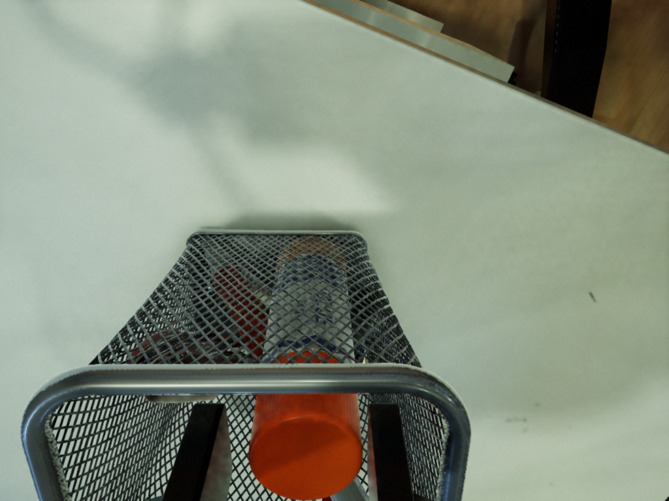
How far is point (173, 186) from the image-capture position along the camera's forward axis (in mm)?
213

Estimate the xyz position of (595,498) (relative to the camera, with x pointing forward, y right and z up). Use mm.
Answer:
(295, 135, -128)

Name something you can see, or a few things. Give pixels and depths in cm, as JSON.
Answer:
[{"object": "grey mesh organiser", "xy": [387, 381], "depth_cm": 11.8}]

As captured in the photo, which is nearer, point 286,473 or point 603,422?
point 286,473

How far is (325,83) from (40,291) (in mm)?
142

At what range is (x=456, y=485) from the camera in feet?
0.431

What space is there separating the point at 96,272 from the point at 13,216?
0.036 meters

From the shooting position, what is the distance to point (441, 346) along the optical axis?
9.82 inches

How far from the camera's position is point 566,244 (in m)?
0.230

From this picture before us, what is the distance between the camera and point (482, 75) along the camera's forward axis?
200 millimetres

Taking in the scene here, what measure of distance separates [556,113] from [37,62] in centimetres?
18.2

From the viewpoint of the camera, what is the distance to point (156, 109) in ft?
0.658

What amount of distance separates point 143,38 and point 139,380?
0.410 feet

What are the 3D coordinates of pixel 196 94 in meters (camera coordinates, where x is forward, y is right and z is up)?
(0.199, -0.048, 0.054)

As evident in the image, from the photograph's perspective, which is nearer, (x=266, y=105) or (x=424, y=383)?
(x=424, y=383)

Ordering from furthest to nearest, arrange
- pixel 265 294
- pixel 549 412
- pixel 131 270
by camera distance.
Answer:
pixel 549 412, pixel 131 270, pixel 265 294

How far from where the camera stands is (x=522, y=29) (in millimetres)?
887

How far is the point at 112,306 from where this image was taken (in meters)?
0.235
